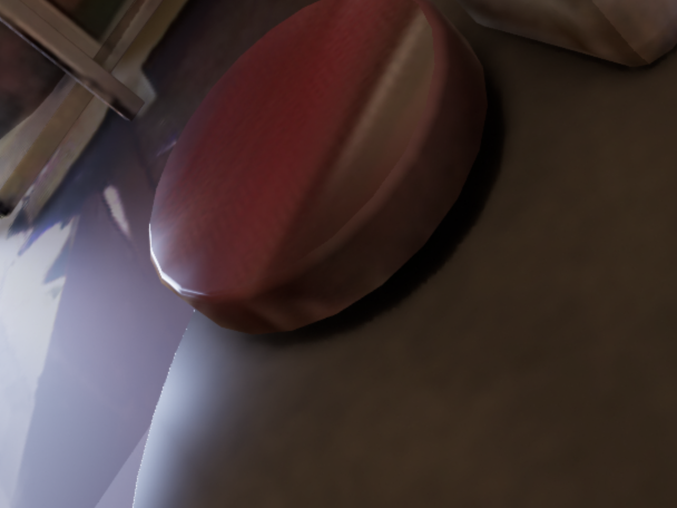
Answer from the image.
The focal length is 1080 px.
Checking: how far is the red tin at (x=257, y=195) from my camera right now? 39.2 cm
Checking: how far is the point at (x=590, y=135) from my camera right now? 35.3 cm
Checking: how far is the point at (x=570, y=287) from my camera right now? 32.8 cm
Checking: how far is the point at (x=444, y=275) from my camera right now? 36.1 cm
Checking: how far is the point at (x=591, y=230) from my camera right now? 33.4 cm
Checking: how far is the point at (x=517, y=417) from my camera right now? 31.6 cm
